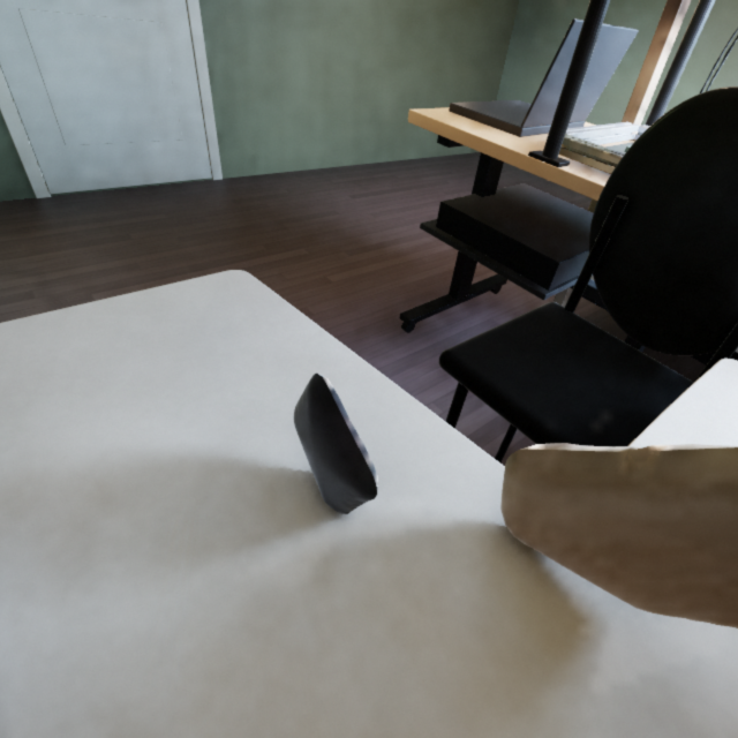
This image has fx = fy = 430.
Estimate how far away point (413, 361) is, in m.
1.589
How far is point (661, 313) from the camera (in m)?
0.797
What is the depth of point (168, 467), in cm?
38.2
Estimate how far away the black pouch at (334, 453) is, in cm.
32.8
